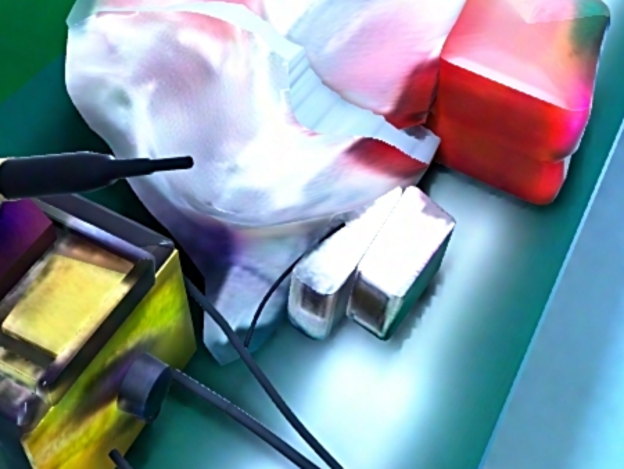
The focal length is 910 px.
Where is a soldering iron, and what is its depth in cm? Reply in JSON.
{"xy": [33, 179], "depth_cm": 34.7}
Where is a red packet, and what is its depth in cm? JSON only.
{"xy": [522, 52], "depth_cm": 57.8}
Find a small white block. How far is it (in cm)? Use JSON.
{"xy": [411, 250], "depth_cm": 52.0}
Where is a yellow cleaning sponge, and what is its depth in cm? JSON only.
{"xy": [75, 299], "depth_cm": 40.7}
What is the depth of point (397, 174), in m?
0.54
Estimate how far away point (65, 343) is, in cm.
39.1
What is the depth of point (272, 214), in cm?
46.6
